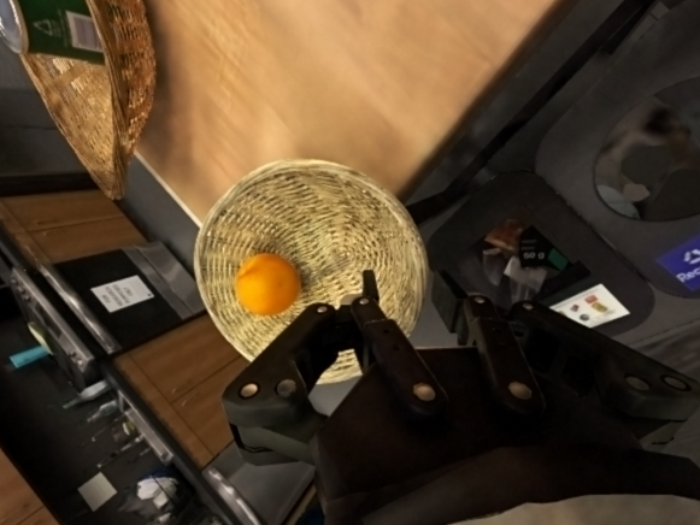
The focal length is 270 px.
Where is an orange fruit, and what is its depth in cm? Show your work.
Location: (266, 272)
Opposite edges: (236, 285), (301, 285)
Size in the image = 301 − 236 = 65 px
Real size ≈ 5.4 cm
Distance = focal length × real size / size in the image = 270 × 5.4 / 65 = 22.4 cm
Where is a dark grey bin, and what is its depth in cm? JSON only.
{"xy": [600, 310], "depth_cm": 53.2}
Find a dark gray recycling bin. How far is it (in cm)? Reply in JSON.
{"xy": [698, 151], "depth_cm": 61.1}
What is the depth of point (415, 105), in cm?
16.3
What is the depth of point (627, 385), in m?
0.076
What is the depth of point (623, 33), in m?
0.621
